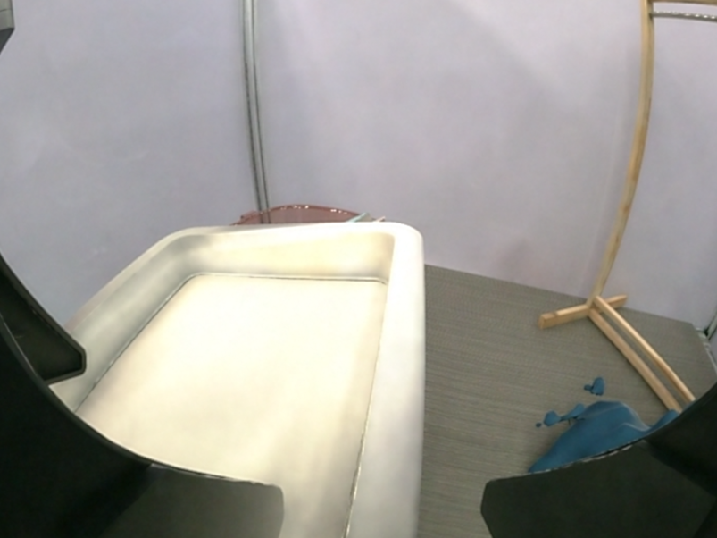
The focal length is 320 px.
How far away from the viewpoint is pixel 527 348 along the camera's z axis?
463 millimetres

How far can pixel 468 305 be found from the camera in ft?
1.865

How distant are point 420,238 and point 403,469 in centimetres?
12.8

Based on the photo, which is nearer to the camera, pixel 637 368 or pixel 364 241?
pixel 364 241

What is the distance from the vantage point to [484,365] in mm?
442

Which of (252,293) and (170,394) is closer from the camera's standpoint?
(170,394)

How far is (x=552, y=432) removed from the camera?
32.8 cm

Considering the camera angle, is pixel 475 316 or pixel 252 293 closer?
pixel 252 293

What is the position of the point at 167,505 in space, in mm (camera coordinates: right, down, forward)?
(-22, 28, 25)

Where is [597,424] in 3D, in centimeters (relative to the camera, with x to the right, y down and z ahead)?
(24.6, 16.1, 23.6)

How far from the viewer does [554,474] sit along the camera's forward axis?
1.73 inches

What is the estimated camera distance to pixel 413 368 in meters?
0.097

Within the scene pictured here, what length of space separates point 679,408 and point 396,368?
0.554 meters

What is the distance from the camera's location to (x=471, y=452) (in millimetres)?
323

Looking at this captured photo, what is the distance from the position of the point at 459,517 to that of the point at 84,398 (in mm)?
348

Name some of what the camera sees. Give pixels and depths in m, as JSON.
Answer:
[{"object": "white box", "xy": [324, 256], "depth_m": 0.203}, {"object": "wooden clothes rack", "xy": [648, 53], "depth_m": 0.255}]

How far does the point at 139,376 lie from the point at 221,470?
0.080m

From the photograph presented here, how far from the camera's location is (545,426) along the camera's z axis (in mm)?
338
